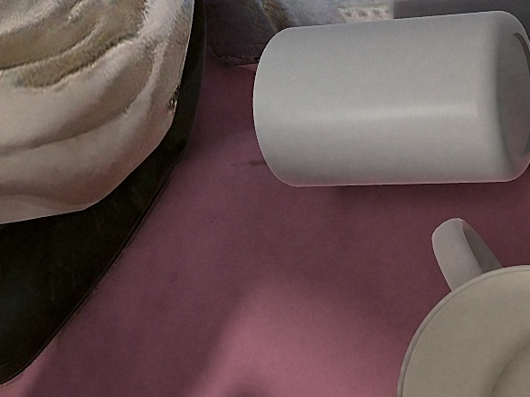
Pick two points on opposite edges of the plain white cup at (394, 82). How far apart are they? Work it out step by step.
Physical size ≈ 7.4 cm
Edge pixels: (392, 19), (398, 184)
Size in pixels = √((398 − 392)² + (184 − 19)²) = 165 px
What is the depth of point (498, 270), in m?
0.245
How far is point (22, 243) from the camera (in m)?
0.473
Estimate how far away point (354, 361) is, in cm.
36.8
